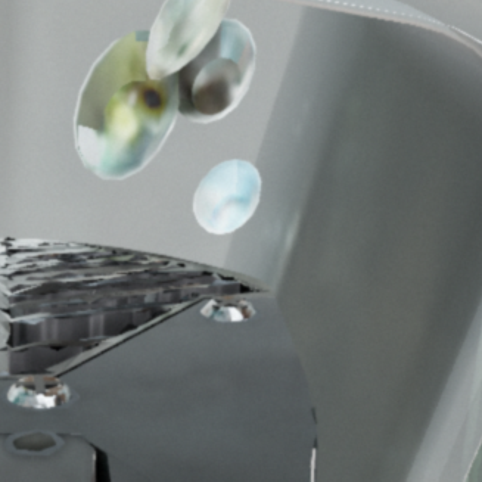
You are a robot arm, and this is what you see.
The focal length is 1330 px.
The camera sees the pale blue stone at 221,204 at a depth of 0.20 m.
